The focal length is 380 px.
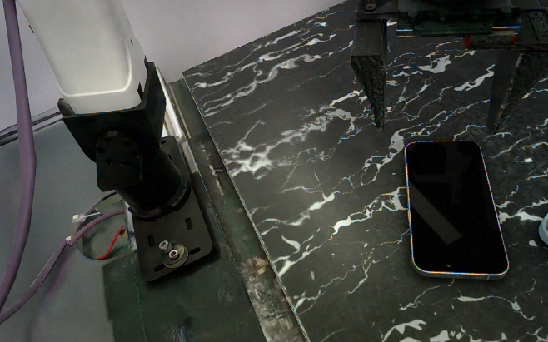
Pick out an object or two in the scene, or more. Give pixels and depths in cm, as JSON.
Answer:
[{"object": "black phone", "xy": [452, 204], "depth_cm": 32.7}]

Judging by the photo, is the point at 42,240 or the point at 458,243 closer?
the point at 458,243

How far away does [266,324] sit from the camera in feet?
1.094

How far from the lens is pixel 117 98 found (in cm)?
29.0

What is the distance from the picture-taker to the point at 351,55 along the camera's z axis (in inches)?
11.26

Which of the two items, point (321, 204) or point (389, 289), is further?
point (321, 204)

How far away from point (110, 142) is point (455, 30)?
0.884 feet

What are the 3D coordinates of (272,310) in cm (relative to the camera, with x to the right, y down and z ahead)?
(-0.1, 12.6, 34.0)

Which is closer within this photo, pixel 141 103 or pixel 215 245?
pixel 141 103

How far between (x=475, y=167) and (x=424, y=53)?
0.207 meters

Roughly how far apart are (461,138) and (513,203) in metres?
0.088

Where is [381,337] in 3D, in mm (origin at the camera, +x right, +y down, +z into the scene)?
(82, 126, 282)

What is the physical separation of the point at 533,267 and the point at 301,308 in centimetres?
18.5

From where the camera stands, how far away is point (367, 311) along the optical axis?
297 mm

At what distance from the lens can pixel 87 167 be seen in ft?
1.658

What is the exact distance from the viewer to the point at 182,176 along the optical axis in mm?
425

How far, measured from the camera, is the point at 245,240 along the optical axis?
39.7 centimetres

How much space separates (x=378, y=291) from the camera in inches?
12.00
